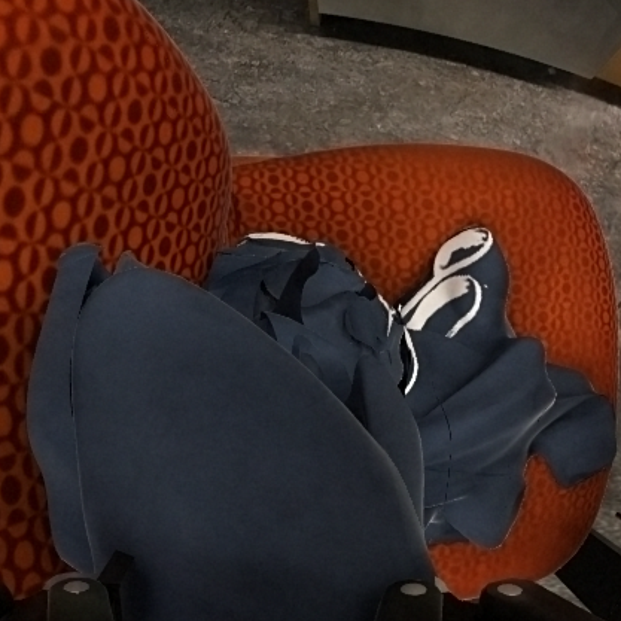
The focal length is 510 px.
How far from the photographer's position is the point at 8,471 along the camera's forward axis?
0.177m

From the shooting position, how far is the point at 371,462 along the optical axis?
118 millimetres

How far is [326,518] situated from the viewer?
0.329 feet

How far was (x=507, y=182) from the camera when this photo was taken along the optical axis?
1.642ft

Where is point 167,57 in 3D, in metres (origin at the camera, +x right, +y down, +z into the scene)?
(-0.073, -0.136, 0.241)

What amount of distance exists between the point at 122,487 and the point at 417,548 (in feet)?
0.226

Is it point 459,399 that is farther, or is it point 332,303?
point 459,399

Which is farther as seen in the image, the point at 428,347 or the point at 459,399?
the point at 428,347

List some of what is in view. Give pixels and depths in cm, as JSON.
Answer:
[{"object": "blue hooded sweatshirt", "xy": [240, 453], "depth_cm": 10.5}]

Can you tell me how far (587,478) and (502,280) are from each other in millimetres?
252

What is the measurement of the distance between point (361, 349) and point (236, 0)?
106.7cm

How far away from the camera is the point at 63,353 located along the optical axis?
0.155m

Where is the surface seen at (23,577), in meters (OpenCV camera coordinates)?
(-0.120, 0.113, 0.170)

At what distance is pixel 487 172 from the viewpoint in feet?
1.642

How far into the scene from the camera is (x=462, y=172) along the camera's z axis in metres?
0.498

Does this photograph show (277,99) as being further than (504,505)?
Yes

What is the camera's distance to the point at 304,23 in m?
1.058

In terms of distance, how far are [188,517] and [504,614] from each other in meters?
0.066
